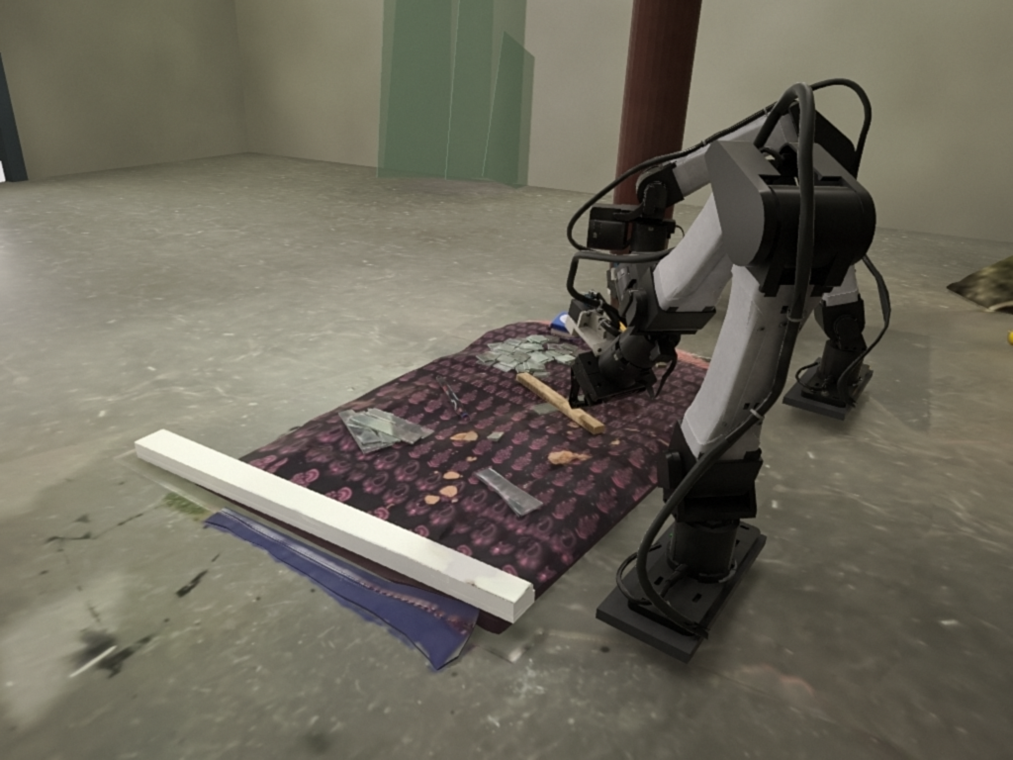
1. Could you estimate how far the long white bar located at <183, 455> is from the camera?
roughly 93.4 cm
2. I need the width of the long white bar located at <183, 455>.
roughly 4.4 cm
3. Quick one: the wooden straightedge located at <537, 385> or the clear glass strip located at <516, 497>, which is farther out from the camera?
the wooden straightedge
